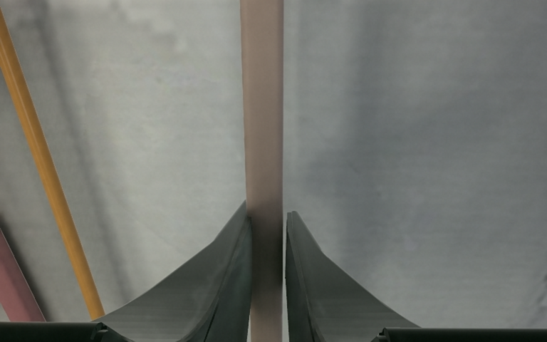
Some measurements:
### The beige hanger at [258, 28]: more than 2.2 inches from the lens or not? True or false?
true

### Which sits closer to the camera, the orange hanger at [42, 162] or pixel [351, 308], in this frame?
pixel [351, 308]

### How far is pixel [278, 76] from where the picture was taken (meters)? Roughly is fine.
0.11 meters

